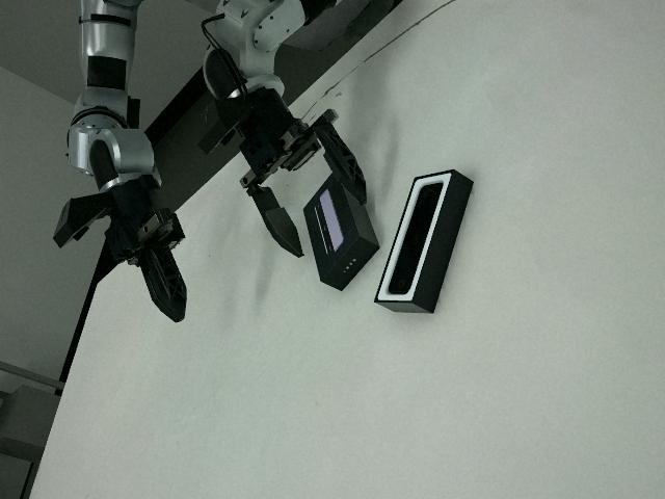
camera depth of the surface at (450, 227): 53.0cm
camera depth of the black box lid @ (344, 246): 61.3cm
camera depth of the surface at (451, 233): 53.1cm
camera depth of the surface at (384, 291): 54.3cm
